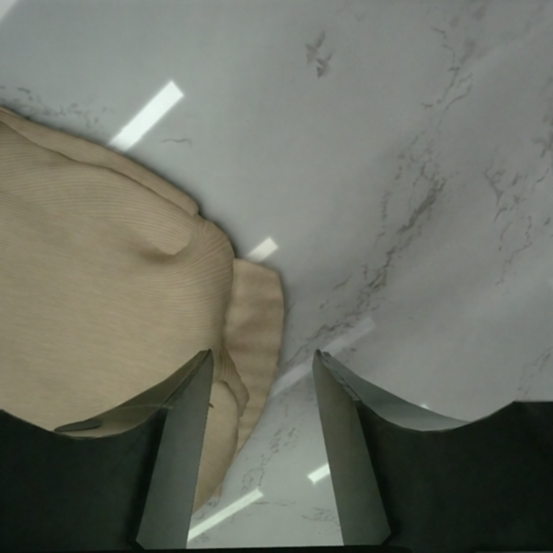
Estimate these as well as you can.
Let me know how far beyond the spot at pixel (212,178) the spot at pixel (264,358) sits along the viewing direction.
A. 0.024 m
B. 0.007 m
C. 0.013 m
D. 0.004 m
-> A.
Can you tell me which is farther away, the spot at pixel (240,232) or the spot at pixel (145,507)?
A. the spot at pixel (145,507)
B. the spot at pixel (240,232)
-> B.
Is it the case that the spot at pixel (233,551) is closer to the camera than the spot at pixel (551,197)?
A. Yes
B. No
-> A.
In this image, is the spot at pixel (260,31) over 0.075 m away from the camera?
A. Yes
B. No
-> A.
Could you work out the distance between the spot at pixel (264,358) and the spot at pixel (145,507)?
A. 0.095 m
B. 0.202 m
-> A.
